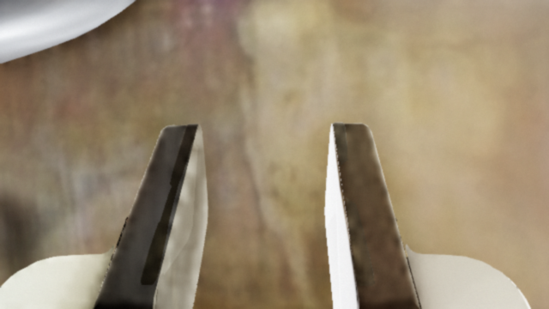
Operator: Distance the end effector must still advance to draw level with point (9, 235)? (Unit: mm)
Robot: 29 millimeters.
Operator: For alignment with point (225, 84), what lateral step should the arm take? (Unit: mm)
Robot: Left: 12 millimeters.
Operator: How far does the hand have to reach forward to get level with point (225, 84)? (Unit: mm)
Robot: 51 millimeters.
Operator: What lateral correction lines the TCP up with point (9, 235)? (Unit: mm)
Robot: Left: 74 millimeters.
